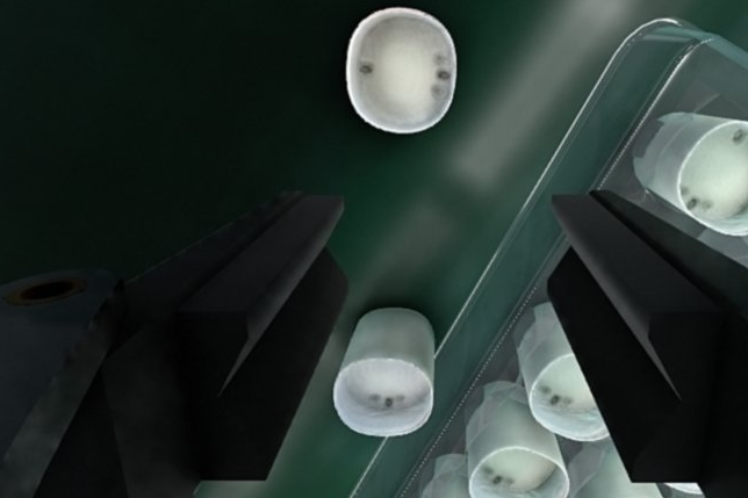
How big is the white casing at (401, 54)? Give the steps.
Real size ≈ 3.1 cm
Opposite edges: (401, 8), (401, 133)
Size in pixels = 133 − 8 = 125 px
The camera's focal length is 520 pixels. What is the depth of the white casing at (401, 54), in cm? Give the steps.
Depth = focal length × real size ÷ size in pixels = 520 × 3.1 ÷ 125 = 12.9 cm
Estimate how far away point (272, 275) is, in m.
0.064
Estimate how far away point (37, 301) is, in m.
0.044
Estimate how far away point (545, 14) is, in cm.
15.8
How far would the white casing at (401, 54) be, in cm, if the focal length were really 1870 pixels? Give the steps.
Depth = focal length × real size ÷ size in pixels = 1870 × 3.1 ÷ 125 = 46.4 cm
